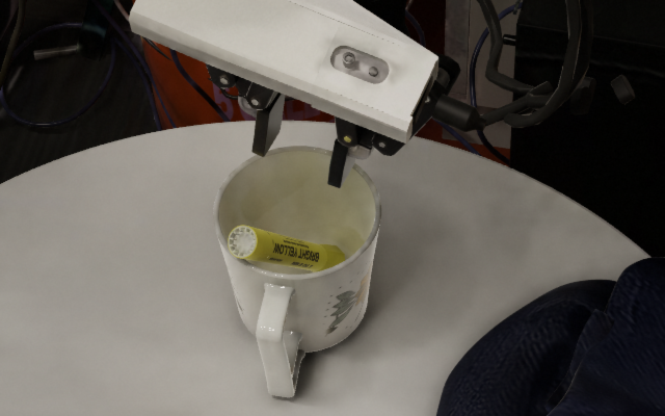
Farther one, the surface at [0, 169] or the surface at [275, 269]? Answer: surface at [0, 169]
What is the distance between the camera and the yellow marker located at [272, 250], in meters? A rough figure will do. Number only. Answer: 1.1
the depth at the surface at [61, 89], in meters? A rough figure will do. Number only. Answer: 2.3
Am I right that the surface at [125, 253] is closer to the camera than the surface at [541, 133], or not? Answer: Yes
